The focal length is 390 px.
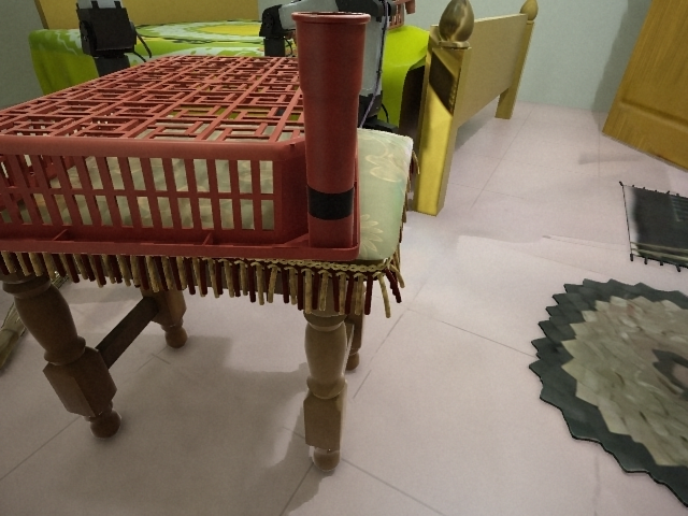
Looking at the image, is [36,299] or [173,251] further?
[36,299]

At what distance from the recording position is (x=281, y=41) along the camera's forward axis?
111.6 centimetres

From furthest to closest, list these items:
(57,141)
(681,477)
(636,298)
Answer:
(636,298) → (681,477) → (57,141)

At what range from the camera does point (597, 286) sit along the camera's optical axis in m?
1.15

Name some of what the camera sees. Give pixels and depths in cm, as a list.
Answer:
- dark door mat [649, 212]: 155.2 cm
- wooden stool [334, 325]: 48.8 cm
- red lattice rack [285, 243]: 31.9 cm
- red leg [334, 152]: 25.9 cm

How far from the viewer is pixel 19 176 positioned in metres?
0.30

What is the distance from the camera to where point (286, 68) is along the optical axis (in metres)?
0.56

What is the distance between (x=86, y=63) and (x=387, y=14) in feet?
5.64

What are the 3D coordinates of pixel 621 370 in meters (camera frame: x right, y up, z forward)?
(0.631, -0.255, 0.888)

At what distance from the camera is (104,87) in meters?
0.44

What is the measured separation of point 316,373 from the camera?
0.54m

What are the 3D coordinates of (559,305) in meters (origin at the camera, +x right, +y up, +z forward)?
(0.590, -0.131, 1.070)

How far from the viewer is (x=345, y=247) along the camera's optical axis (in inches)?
12.09

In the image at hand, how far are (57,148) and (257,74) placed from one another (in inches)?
11.70

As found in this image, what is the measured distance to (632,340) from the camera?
3.173 feet

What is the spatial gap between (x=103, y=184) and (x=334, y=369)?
36.0 cm

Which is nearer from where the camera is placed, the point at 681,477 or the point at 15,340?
the point at 681,477

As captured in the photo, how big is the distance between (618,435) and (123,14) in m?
1.23
